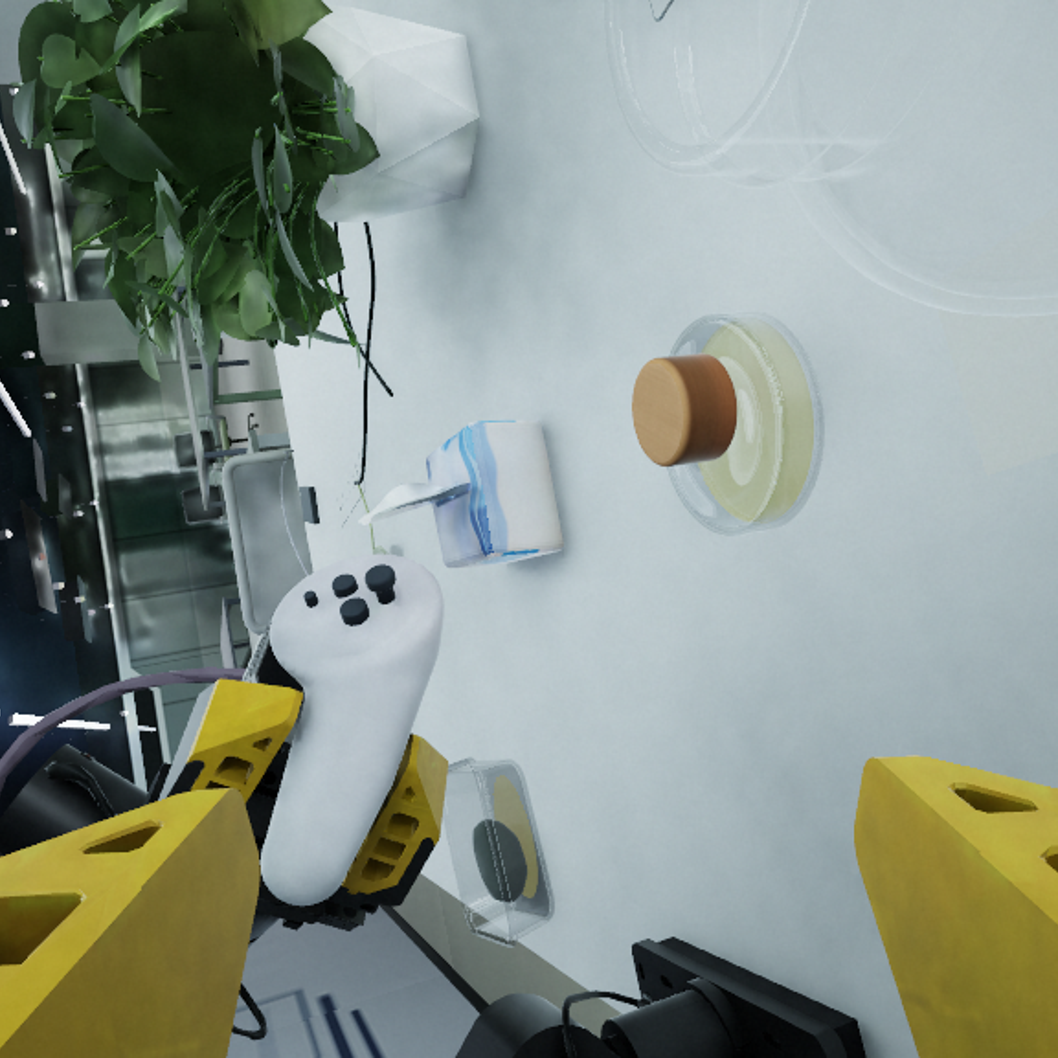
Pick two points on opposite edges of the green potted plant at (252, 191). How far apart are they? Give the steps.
Real span ~ 29.5 cm
Opposite edges: (72, 191), (466, 191)
Apparent span = 466 - 72 = 394 px
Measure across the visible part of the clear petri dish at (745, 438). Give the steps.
Real span ~ 9.9 cm
Opposite edges: (745, 310), (745, 534)
Apparent span = 534 - 310 = 224 px
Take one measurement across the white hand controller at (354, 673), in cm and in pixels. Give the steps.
Real span ~ 12.2 cm
Opposite edges: (347, 876), (359, 556)
Apparent span = sqrt((359 - 347)**2 + (876 - 556)**2) = 320 px
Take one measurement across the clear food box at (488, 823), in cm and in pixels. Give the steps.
Real span ~ 15.4 cm
Opposite edges: (473, 759), (517, 940)
Apparent span = sqrt((517 - 473)**2 + (940 - 759)**2) = 186 px
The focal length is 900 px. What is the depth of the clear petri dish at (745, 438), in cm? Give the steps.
Depth = focal length * real span / apparent span = 900 * 9.9 / 224 = 39.8 cm
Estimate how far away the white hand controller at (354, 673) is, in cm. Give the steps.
Depth = focal length * real span / apparent span = 900 * 12.2 / 320 = 34.3 cm
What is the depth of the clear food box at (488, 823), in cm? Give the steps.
Depth = focal length * real span / apparent span = 900 * 15.4 / 186 = 74.5 cm
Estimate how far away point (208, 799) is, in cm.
8.9
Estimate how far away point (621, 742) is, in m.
0.616
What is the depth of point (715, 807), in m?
0.510
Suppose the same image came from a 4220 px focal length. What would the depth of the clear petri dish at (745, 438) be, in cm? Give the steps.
Depth = focal length * real span / apparent span = 4220 * 9.9 / 224 = 186.5 cm
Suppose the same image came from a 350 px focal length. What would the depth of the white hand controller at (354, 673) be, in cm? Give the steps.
Depth = focal length * real span / apparent span = 350 * 12.2 / 320 = 13.3 cm
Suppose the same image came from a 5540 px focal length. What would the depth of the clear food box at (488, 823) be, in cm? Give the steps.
Depth = focal length * real span / apparent span = 5540 * 15.4 / 186 = 458.7 cm
